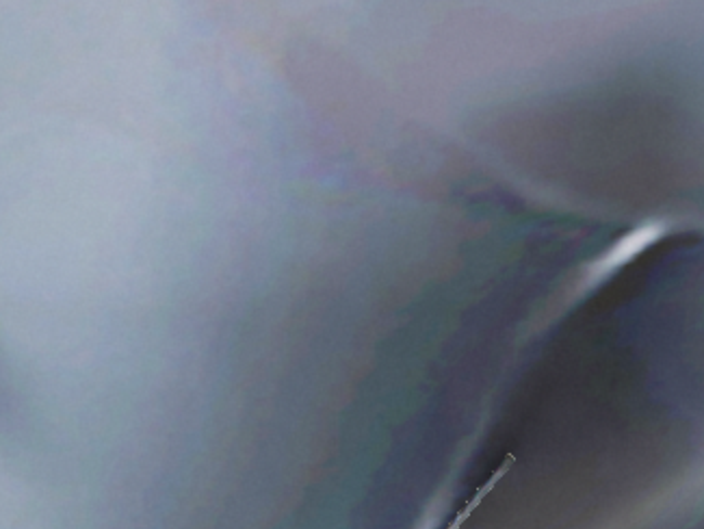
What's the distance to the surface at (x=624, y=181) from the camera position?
I'd say 0.173 metres.
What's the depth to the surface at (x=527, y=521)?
Looks like 0.200 metres.
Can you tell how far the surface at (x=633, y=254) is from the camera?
It's 0.179 metres away.
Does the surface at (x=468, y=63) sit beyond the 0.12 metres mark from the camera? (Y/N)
Y
